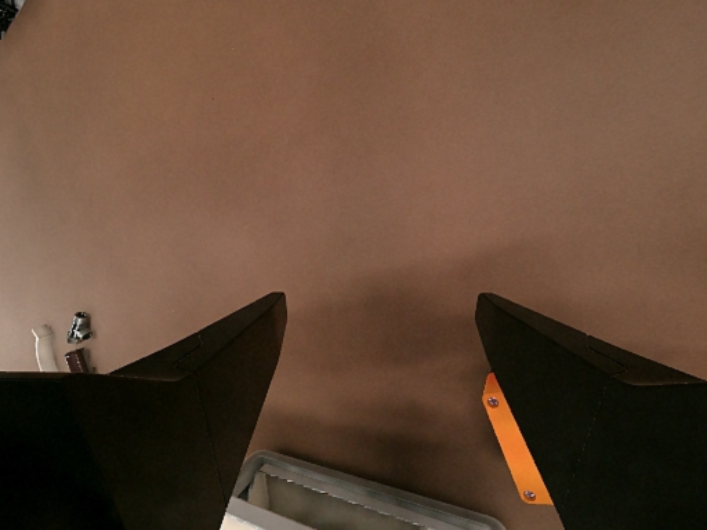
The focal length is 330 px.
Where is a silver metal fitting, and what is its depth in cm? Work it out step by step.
Position in the image: (73, 336)
Opposite edges: (79, 311), (79, 343)
Apparent size = 343 - 311 = 32 px
True size ≈ 6.1 cm
Depth = focal length · true size / apparent size = 330 · 6.1 / 32 = 62.9 cm
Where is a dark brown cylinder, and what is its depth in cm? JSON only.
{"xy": [79, 365], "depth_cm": 61.0}
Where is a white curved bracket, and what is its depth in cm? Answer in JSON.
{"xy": [44, 356], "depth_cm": 69.3}
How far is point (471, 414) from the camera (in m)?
0.30
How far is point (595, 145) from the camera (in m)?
0.22
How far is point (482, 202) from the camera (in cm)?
26.1
